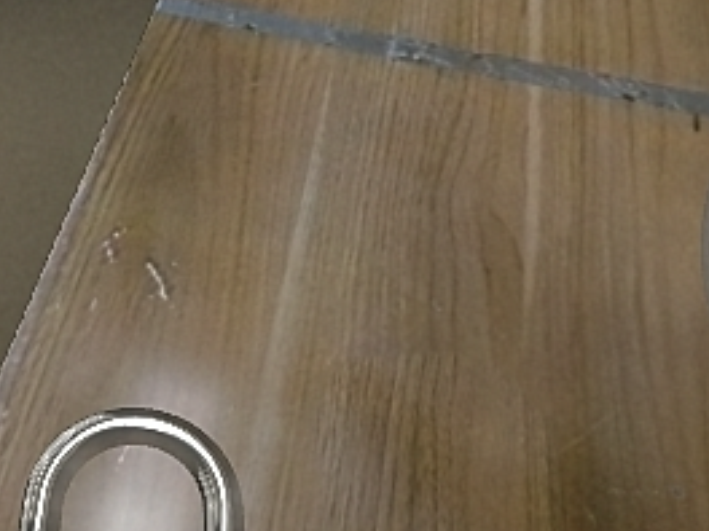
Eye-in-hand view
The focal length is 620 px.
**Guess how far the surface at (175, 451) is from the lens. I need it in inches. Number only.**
4.5

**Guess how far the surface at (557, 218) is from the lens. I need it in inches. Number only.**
14.0

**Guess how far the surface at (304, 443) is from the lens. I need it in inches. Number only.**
9.8

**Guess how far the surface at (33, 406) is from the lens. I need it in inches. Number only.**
8.8

